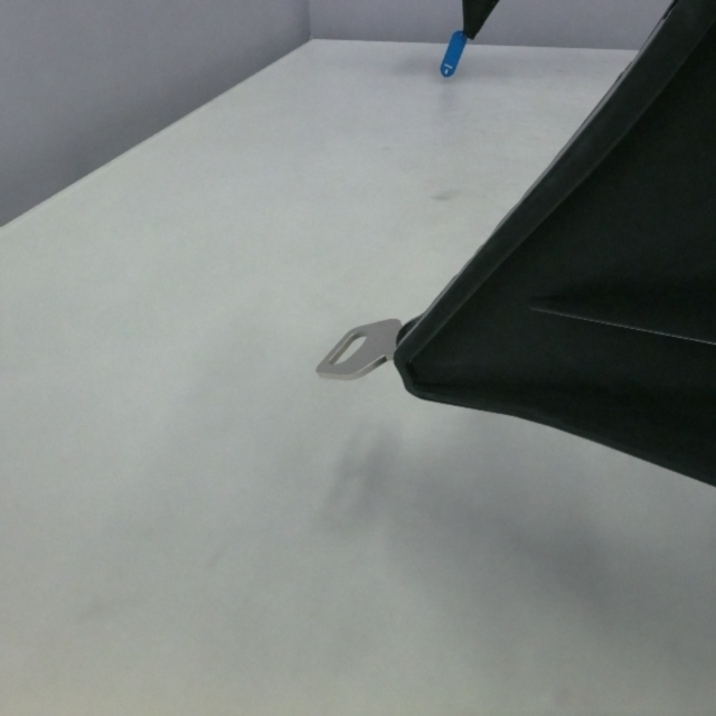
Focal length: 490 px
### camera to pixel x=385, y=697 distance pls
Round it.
around 0.12 meters

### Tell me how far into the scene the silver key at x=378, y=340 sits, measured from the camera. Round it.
around 0.12 meters

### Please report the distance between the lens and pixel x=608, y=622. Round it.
around 0.13 meters

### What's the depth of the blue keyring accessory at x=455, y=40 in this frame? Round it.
around 0.57 meters

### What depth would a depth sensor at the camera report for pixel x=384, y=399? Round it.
around 0.19 meters

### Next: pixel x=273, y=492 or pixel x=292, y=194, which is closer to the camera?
pixel x=273, y=492

